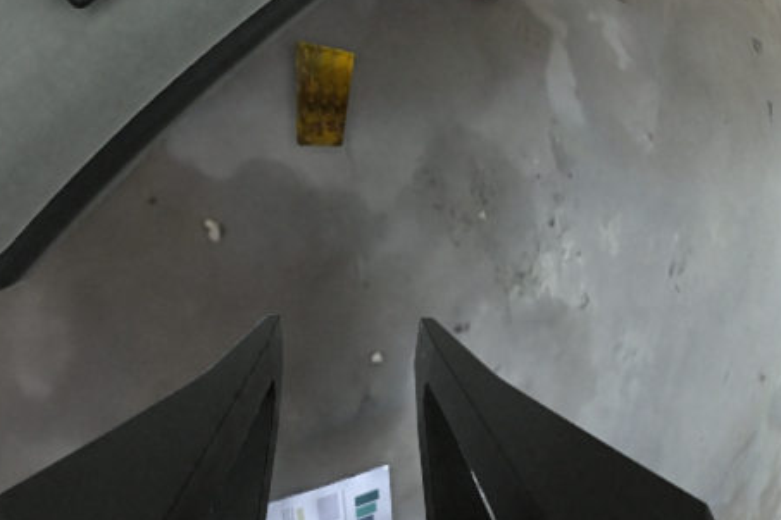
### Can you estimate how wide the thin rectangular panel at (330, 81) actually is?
approx. 45 mm

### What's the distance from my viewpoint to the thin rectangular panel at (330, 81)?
approx. 408 mm

